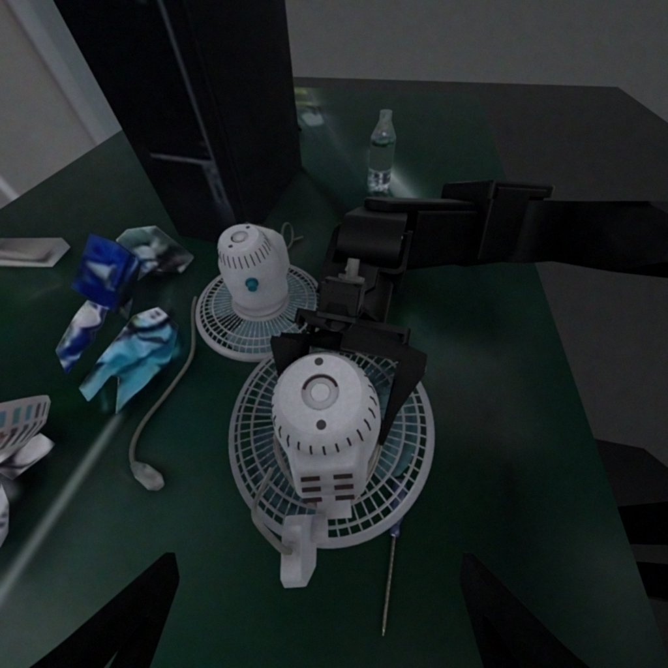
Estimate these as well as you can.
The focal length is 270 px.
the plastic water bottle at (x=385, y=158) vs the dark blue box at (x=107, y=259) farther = plastic water bottle
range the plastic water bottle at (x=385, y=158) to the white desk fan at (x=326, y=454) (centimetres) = 75.9
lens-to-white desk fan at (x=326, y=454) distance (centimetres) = 17.3
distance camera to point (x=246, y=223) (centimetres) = 61.7
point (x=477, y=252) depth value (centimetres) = 35.9
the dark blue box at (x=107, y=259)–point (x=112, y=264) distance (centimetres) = 1.1
